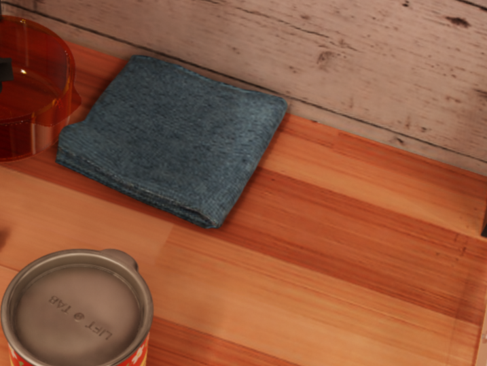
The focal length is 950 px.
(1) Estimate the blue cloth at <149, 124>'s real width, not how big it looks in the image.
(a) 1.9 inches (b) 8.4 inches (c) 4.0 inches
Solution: (c)
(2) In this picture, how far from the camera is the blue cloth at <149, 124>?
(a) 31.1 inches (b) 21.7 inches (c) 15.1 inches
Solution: (b)
